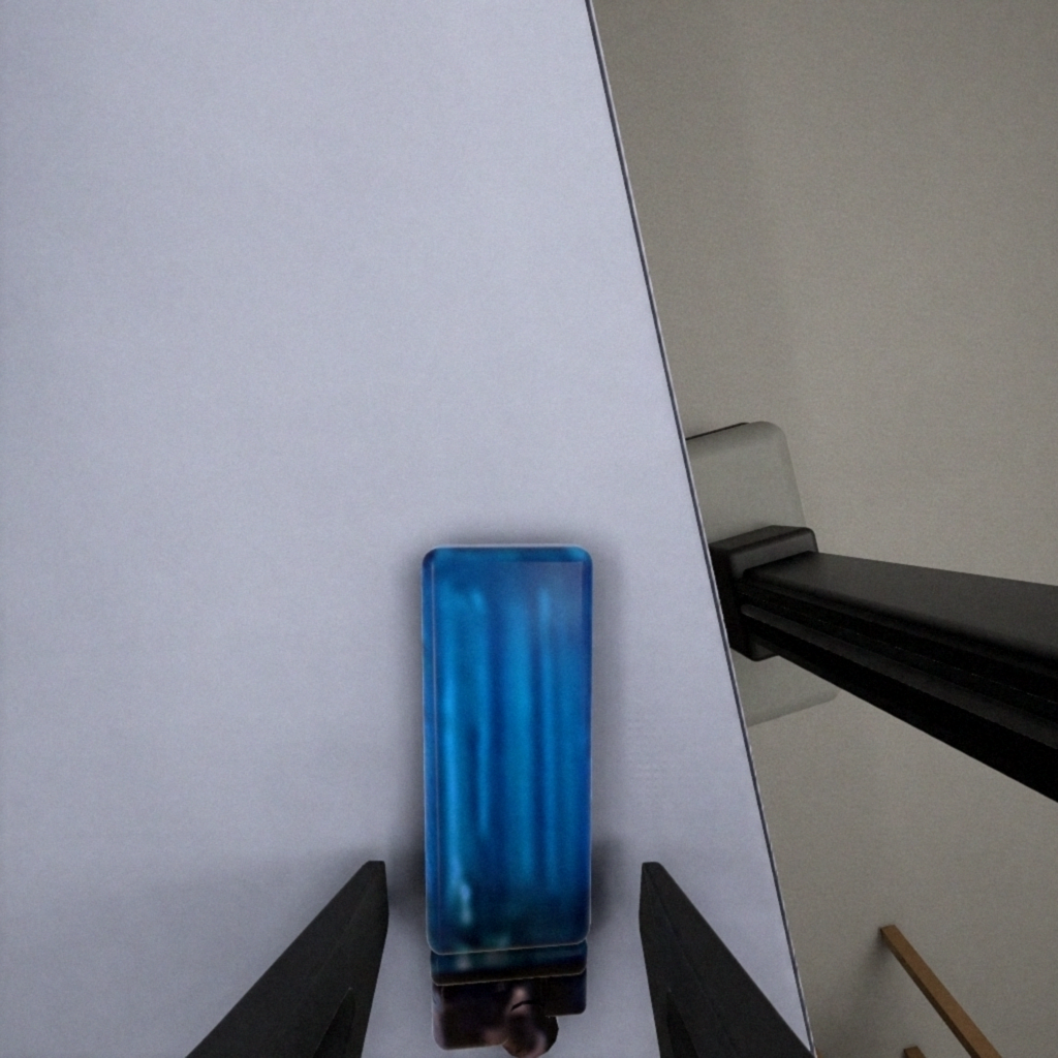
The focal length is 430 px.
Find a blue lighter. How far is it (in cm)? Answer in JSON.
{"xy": [483, 848], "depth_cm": 6.8}
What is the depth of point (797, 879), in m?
0.90
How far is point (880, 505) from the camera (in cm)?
87.3
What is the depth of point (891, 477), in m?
0.87
